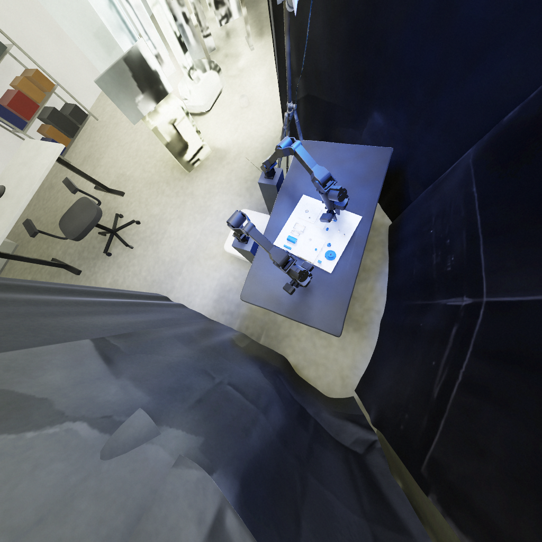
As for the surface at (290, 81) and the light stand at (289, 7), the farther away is the surface at (290, 81).
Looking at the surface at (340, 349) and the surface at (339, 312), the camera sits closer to the surface at (339, 312).
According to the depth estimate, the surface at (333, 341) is 58.4 inches from the camera.
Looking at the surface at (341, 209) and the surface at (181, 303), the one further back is the surface at (181, 303).
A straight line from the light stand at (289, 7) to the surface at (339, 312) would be 47.2 inches long.
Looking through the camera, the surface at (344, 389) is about 54.4 inches away.
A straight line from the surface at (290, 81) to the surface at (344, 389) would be 86.7 inches long.
